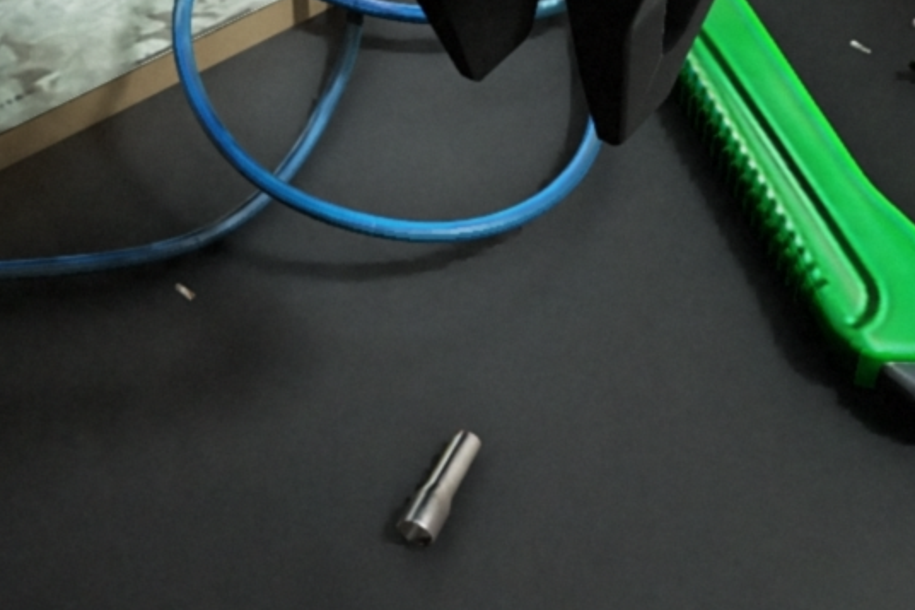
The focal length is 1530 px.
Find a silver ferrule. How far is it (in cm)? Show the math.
Position in the image: (436, 510)
Endpoints: (410, 541), (470, 433)
Apparent size = sqrt((470 - 410)**2 + (541 - 433)**2) = 124 px
Physical size ~ 2.1 cm
Depth = focal length * physical size / apparent size = 1530 * 2.1 / 124 = 25.9 cm
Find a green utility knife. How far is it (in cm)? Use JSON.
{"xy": [746, 129], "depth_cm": 30.6}
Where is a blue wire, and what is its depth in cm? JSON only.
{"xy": [518, 219], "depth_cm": 29.0}
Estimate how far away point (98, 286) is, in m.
0.294
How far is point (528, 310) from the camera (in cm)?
29.2
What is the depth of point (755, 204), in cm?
29.9
